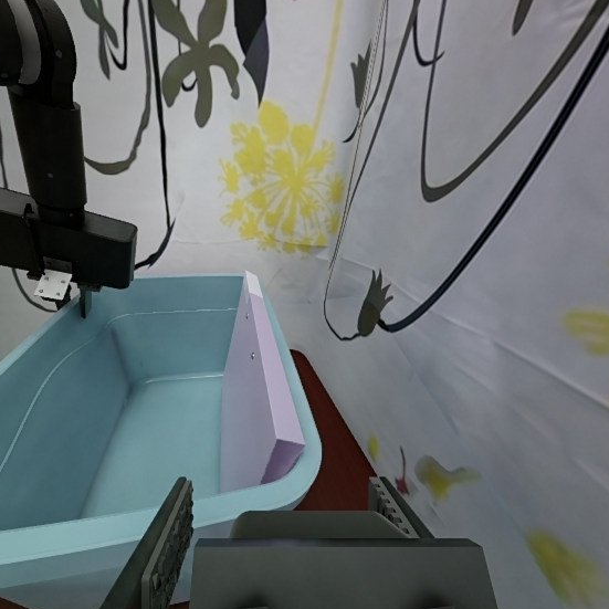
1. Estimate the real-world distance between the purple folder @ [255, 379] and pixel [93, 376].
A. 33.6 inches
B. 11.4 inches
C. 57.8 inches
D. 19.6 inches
B. 11.4 inches
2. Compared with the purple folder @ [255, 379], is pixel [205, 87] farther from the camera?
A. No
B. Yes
B. Yes
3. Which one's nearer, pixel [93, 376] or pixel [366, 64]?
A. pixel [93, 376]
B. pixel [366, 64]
A. pixel [93, 376]
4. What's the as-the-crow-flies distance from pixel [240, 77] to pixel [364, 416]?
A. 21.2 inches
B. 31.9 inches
A. 21.2 inches
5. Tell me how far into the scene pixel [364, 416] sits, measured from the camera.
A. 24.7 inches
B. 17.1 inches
B. 17.1 inches
